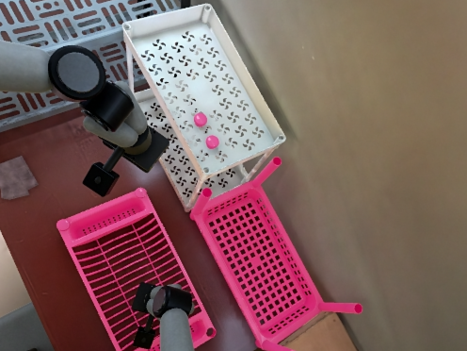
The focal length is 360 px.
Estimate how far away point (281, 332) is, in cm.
99.0
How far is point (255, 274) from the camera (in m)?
1.061
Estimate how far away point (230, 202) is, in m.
1.059
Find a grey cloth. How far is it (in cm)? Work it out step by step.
Location: (14, 187)
Endpoints: (4, 161), (21, 196)
Apparent size = sqrt((21 - 4)^2 + (196 - 161)^2) = 39 px
Physical size: about 10.0 cm
Depth = focal length * physical size / apparent size = 360 * 10.0 / 39 = 92.3 cm
